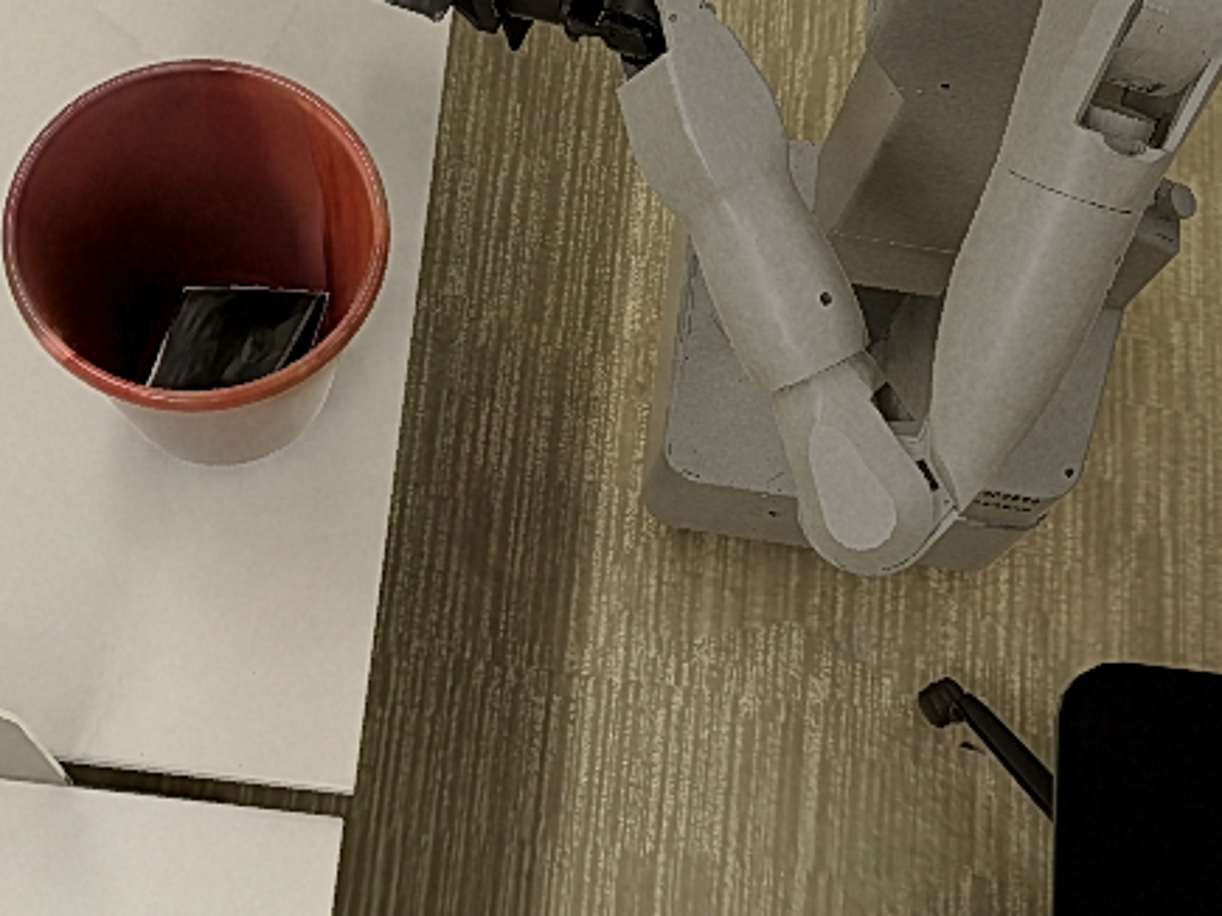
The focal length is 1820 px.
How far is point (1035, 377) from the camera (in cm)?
137.5
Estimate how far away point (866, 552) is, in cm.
145.1
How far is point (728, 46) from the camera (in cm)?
142.5
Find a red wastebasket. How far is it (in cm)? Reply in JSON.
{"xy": [82, 285], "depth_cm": 159.5}
